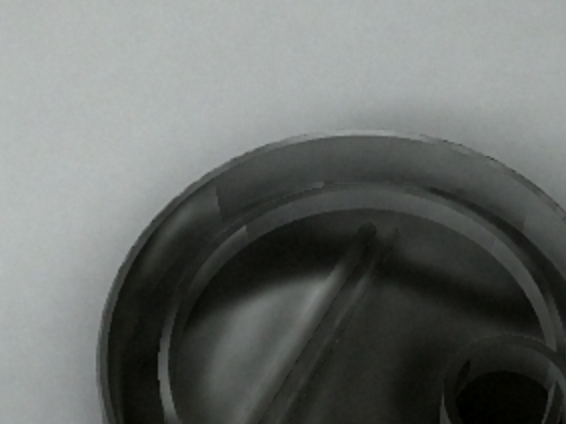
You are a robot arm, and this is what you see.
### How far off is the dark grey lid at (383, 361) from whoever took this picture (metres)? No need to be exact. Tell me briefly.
Roughly 0.17 metres from the viewpoint.

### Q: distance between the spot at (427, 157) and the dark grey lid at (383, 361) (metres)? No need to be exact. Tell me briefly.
Estimated: 0.04 metres.

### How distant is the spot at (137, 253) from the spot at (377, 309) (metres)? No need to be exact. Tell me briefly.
Approximately 0.04 metres.

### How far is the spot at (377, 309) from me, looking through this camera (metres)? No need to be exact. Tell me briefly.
Depth: 0.18 metres.

